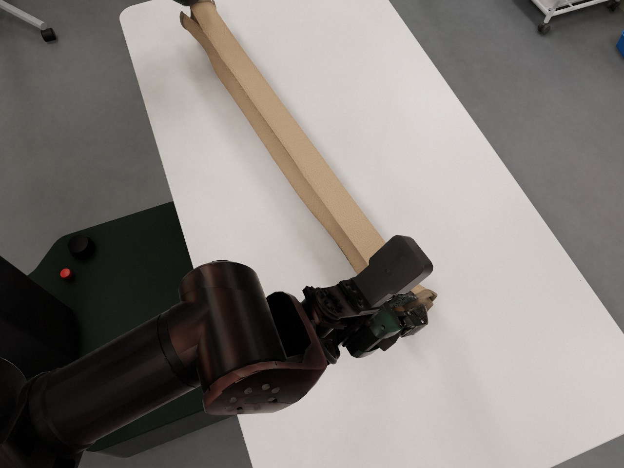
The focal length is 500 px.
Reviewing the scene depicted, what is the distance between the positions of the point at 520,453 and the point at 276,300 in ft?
1.506

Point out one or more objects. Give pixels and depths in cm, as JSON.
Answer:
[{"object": "rack", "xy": [555, 4], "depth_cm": 214.5}, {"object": "brown towel", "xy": [302, 151], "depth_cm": 87.4}]

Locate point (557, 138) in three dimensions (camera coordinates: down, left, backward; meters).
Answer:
(-0.375, -0.966, -1.967)

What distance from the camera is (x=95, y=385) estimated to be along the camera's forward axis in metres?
0.430

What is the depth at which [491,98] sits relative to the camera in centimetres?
207.5

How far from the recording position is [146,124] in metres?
2.032

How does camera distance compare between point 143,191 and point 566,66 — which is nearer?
point 143,191

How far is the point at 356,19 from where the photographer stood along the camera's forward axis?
3.732 feet

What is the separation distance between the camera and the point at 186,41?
1.122 m

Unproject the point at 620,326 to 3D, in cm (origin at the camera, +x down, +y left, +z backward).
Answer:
(29.6, -98.2, -159.5)

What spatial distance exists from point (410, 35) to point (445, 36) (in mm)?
1296

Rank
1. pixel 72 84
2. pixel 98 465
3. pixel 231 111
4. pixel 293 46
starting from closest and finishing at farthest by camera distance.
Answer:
pixel 231 111
pixel 293 46
pixel 98 465
pixel 72 84

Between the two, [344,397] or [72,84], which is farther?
[72,84]

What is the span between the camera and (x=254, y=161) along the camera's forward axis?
959 millimetres

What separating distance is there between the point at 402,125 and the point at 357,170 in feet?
0.468

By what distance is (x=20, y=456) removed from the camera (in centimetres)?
40.4

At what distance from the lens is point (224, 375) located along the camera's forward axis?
0.389 meters

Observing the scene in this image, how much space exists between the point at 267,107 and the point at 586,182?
145.0cm
